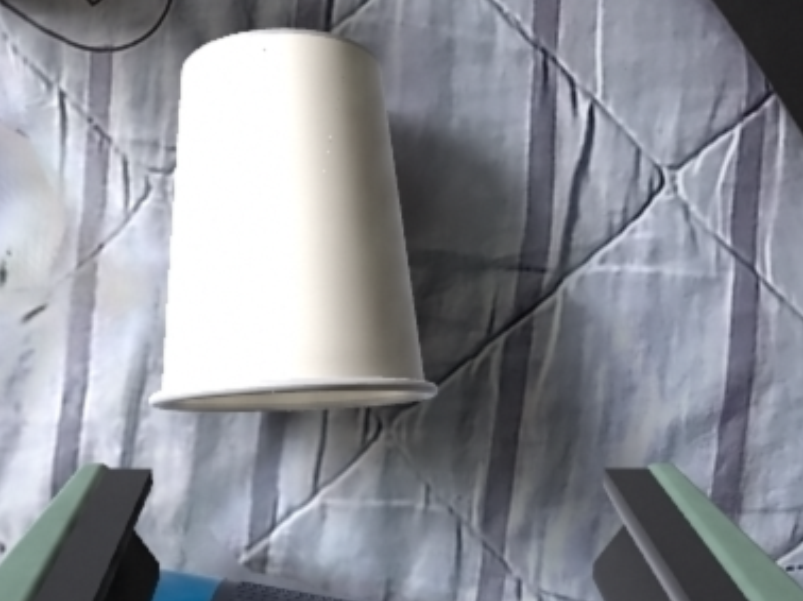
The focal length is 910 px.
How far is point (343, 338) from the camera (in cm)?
20.1
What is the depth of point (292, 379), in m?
0.20
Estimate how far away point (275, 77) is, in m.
0.21
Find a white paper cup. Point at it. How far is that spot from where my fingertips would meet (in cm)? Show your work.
Where the fingertips would meet: at (373, 486), depth: about 17.1 cm
White paper cup: at (268, 228), depth: about 20.3 cm
Forward = object depth - fingertip depth = 20.3 - 17.1 = 3.2 cm
Right of the fingertips: about -2.2 cm
Down from the fingertips: about -5.4 cm
Straight-line distance = sqrt(forward^2 + right^2 + down^2) = sqrt(3.2^2 + (-2.2)^2 + (-5.4)^2) = 6.7 cm
